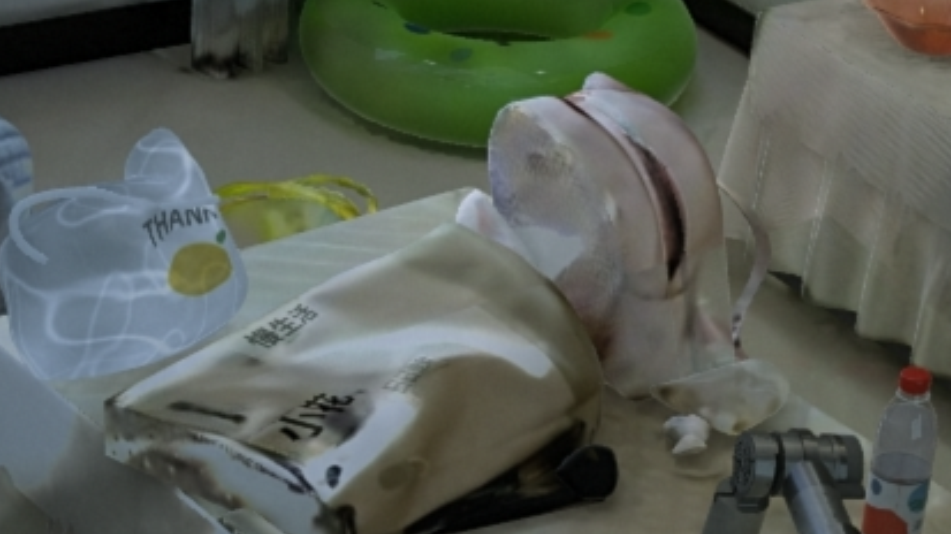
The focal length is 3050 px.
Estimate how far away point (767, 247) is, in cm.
352.2
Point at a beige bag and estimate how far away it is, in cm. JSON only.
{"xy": [477, 357], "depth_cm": 316.3}
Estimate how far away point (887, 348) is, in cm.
440.9
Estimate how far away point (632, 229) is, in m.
3.297
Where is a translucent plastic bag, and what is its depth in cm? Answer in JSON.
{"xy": [125, 286], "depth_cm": 326.9}
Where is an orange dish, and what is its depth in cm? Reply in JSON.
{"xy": [919, 21], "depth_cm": 442.7}
